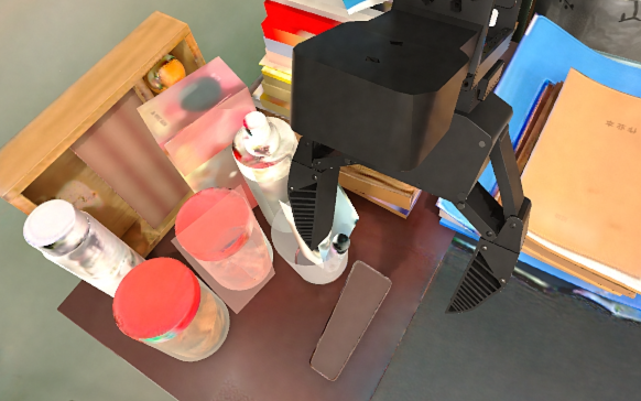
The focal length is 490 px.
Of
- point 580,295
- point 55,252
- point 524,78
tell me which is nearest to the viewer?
point 55,252

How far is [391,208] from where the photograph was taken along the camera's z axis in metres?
0.55

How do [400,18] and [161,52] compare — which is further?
[161,52]

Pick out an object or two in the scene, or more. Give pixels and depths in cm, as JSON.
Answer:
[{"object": "tall white bottle", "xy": [96, 261], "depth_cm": 42.3}, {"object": "kraft notebook", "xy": [607, 145], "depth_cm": 48.8}, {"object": "translucent pink sheet", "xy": [237, 270], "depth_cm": 46.8}]

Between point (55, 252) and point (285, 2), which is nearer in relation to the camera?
point (55, 252)

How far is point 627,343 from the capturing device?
1.500 feet

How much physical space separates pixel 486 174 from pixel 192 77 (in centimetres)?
32.2

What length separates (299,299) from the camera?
0.52m

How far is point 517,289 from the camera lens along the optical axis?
0.49 meters

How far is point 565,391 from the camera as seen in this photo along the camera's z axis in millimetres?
446

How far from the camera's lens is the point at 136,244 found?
571mm

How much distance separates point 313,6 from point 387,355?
33.6 centimetres

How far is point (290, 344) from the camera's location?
0.50 m

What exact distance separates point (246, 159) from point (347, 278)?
6.74 inches

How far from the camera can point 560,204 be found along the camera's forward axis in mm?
470

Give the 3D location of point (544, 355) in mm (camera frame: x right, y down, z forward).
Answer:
(215, 148, 463)

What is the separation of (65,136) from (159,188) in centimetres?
14.8

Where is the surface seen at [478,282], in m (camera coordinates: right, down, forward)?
(0.092, 0.048, 0.281)
